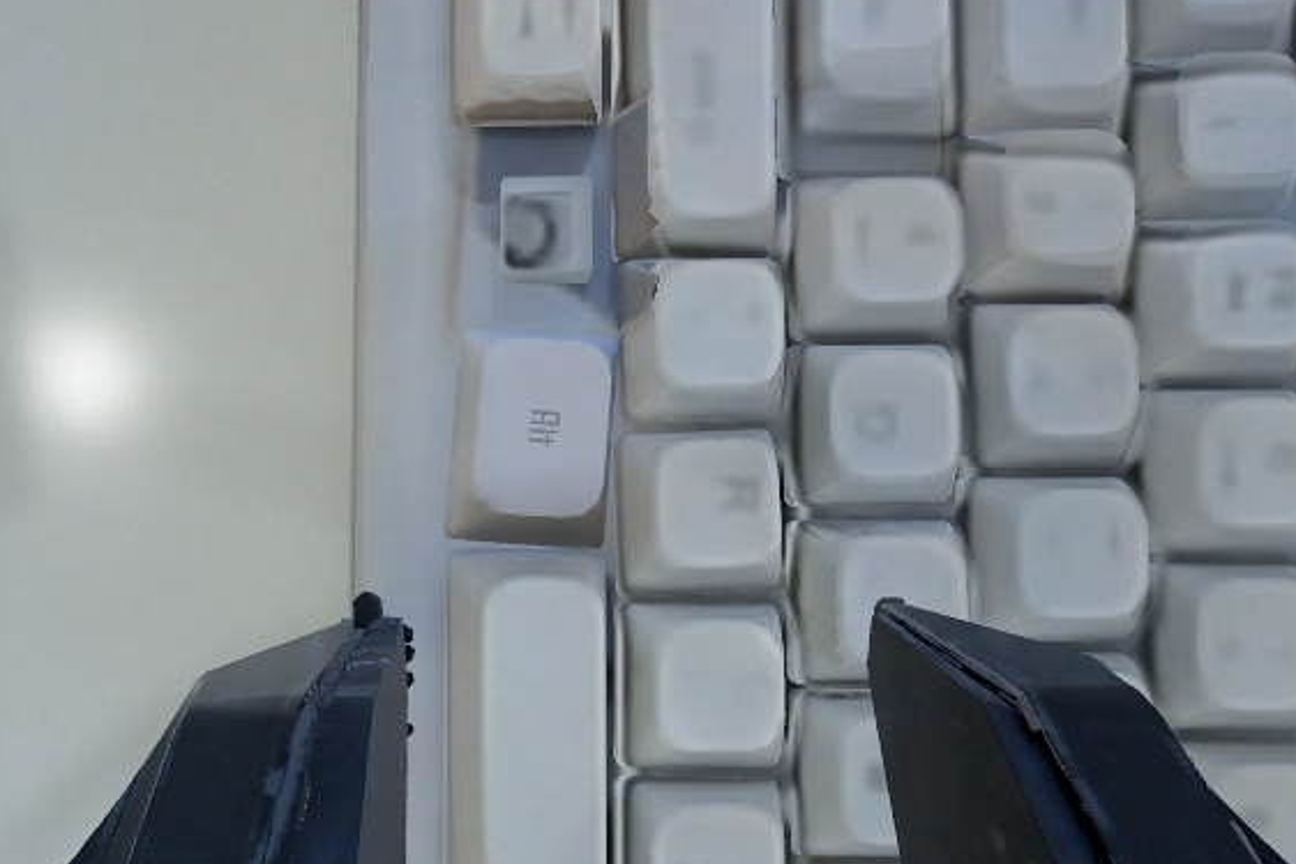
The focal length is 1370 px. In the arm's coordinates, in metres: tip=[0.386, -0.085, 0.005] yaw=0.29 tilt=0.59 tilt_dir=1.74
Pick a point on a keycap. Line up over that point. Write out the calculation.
Keycap: at (554, 494)
Where the gripper would land: (569, 639)
Error right in the picture ~ -0.001 m
Error up in the picture ~ 0.015 m
Picture right, in the arm's axes = (cos(yaw), sin(yaw)) = (cos(0.29), sin(0.29)) = (0.958, 0.286)
Picture up, in the arm's axes = (-sin(yaw), cos(yaw)) = (-0.286, 0.958)
Move = error right * picture right + error up * picture up = -0.001 * (0.958, 0.286) + 0.015 * (-0.286, 0.958) = (-0.005, 0.014) m
Target = tip + move = (0.386, -0.085) + (-0.005, 0.014) = (0.381, -0.071) m
Length of the move = sqrt((-0.005)**2 + 0.014**2) = 0.015 m
Already lined up (within 0.02 m)? 0.015 < 0.02, so yes
